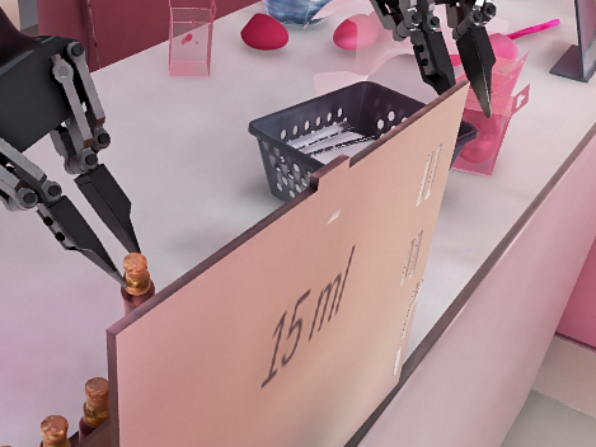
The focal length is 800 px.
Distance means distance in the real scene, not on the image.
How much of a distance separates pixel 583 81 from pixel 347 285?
2.276 ft

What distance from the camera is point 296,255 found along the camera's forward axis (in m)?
0.303

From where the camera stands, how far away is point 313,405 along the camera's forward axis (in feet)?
1.262

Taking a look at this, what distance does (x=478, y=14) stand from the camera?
22.24 inches

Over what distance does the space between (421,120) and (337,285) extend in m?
0.081

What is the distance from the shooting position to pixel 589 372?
5.223 ft

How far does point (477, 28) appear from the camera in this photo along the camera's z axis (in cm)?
56.6

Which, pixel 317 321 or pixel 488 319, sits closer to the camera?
pixel 317 321

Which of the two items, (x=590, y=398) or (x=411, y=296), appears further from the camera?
(x=590, y=398)

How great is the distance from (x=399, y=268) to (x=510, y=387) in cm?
84.2

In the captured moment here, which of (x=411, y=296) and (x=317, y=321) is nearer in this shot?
(x=317, y=321)

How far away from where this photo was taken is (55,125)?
0.389 metres

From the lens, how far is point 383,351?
451 millimetres

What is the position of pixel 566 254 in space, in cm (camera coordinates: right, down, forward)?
(34.3, 4.2, 110.1)

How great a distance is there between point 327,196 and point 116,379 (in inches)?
4.54

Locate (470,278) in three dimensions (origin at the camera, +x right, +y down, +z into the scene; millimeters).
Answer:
(125, 41, 612)

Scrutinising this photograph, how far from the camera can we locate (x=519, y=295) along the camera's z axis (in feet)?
2.770
